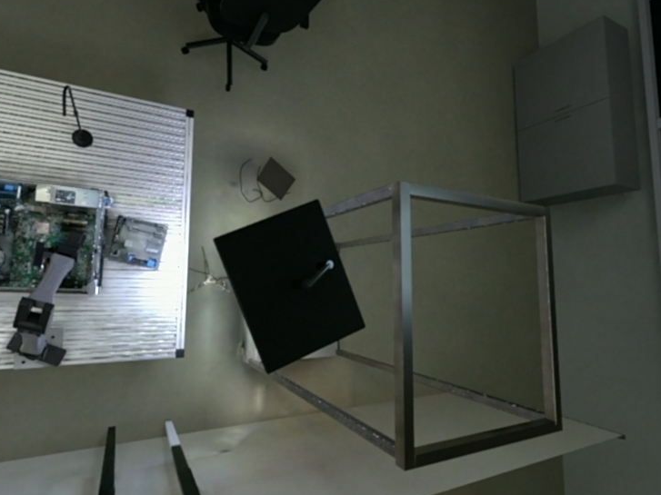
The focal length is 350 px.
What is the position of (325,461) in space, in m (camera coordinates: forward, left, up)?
(1.929, 0.047, -1.183)

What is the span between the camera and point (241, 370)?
2.364 metres

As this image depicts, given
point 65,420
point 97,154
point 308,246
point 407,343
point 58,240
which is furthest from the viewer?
point 65,420

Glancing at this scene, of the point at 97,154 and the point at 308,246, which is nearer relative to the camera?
the point at 308,246

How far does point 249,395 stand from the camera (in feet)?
7.808

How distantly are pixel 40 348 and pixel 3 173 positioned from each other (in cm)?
73.0

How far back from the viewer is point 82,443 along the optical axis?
1.810 m

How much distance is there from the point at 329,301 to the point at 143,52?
224.9 cm

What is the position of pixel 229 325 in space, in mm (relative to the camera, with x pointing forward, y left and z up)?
(2346, 717, -545)

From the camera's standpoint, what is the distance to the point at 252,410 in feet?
7.811

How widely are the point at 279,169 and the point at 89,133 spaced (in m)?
1.416

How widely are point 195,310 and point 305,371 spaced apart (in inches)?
37.89

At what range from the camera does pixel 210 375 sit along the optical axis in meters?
2.244

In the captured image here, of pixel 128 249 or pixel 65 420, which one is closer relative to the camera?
pixel 128 249

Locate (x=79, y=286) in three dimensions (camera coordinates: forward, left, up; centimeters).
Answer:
(131.8, 105.4, -16.4)

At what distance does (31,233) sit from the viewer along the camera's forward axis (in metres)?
1.245

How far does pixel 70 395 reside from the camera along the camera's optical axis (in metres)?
1.798

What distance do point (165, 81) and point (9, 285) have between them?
166.7 cm

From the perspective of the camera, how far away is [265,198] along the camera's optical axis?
2579 mm

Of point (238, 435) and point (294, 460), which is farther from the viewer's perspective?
point (238, 435)

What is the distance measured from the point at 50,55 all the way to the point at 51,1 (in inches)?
13.73

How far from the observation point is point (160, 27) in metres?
2.265

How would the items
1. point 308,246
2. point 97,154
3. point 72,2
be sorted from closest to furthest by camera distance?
point 308,246 → point 97,154 → point 72,2
